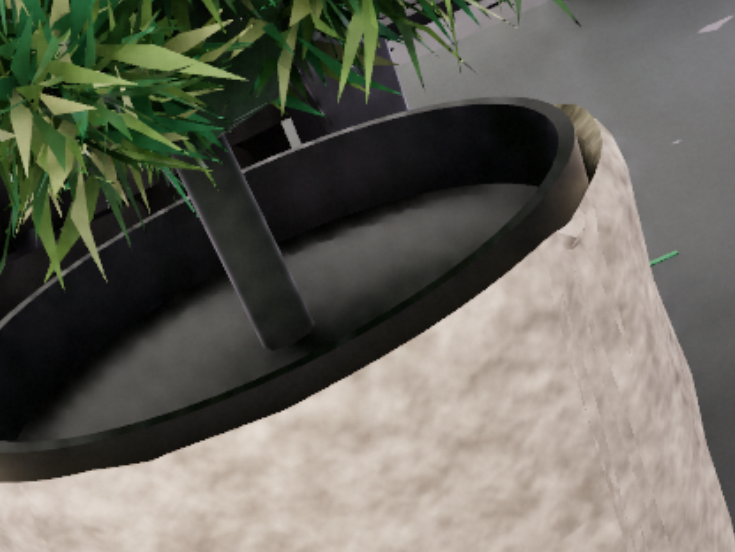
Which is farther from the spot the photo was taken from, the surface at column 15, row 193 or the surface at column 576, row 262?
The more distant is the surface at column 576, row 262.
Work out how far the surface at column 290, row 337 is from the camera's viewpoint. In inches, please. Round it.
It's about 9in away.
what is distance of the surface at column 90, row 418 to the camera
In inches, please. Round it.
Roughly 9in from the viewpoint.
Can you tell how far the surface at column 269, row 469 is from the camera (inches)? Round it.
Estimated at 7in.
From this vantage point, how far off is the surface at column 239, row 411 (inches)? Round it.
Roughly 7in.
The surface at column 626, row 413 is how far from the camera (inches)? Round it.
Depth: 8in.
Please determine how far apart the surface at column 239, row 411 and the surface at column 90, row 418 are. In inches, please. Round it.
Around 2in.
